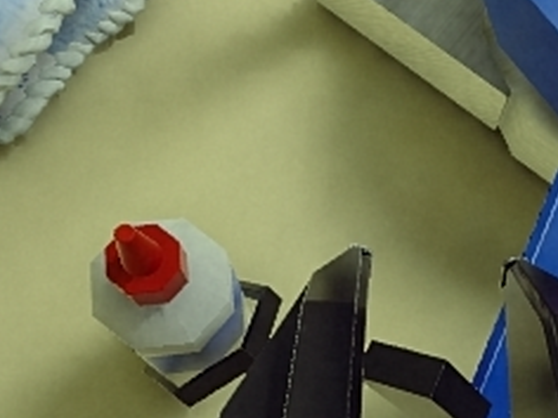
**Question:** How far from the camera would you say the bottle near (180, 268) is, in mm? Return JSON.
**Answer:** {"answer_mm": 179}

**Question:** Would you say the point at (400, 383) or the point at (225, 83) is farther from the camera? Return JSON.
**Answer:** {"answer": "point at (225, 83)"}

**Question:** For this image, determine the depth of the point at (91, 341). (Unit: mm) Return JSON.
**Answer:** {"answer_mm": 258}

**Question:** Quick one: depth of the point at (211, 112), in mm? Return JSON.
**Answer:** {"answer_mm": 287}

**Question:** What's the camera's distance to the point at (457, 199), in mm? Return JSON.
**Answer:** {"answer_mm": 268}

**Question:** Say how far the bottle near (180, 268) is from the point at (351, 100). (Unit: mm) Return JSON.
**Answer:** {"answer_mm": 128}

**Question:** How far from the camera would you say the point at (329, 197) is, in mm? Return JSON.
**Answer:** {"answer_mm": 272}

